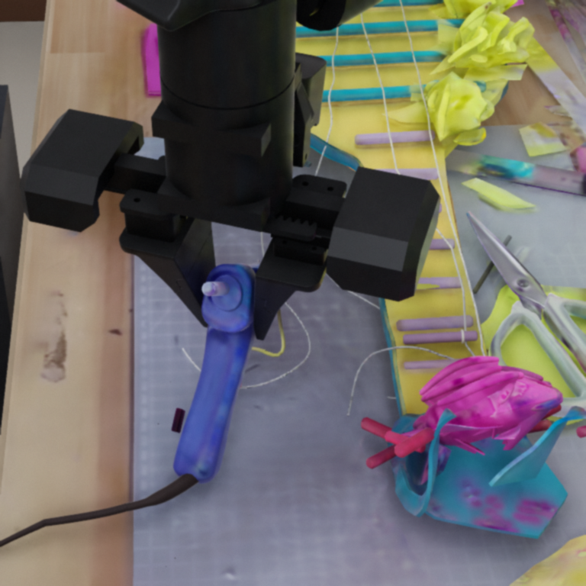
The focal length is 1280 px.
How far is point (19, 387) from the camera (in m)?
0.693
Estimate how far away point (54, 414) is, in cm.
67.9
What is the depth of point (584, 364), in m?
0.703
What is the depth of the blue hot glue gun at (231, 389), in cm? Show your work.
True span ≈ 10.6 cm
Opposite edges: (218, 472), (252, 263)
Span in the image = sqrt((252 - 218)^2 + (472 - 263)^2) = 212 px
Distance = focal length * true span / span in the image = 1280 * 10.6 / 212 = 64.0 cm
